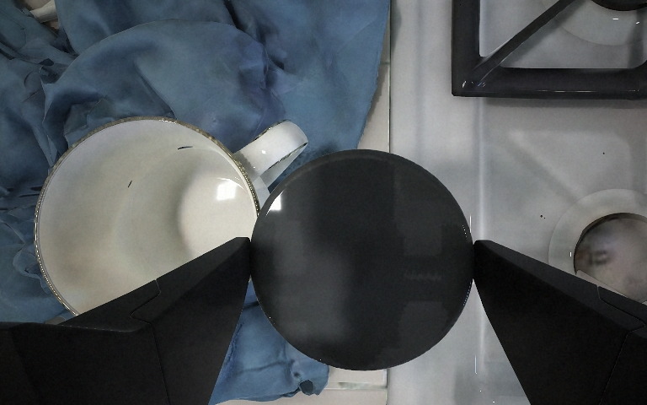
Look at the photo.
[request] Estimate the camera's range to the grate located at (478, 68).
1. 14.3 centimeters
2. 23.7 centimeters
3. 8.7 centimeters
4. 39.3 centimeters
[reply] 2
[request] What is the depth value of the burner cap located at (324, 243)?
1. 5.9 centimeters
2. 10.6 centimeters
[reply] 2
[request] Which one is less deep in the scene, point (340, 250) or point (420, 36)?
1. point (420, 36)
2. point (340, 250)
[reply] 2
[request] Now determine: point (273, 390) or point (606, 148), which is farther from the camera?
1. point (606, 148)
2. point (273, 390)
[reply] 1
